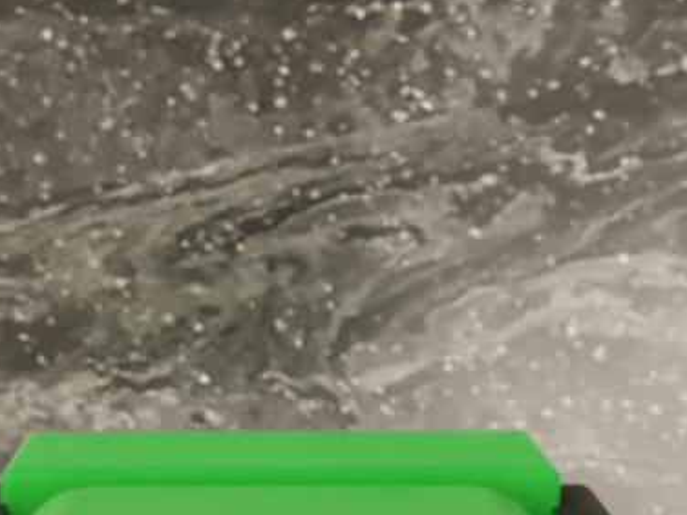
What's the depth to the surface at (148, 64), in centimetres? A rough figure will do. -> 25 centimetres.
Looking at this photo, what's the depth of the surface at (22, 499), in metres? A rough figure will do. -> 0.17 metres.
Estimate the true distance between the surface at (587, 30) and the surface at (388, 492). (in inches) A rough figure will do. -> 4 inches.
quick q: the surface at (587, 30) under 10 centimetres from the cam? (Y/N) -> N.
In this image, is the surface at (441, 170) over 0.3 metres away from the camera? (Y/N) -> N.
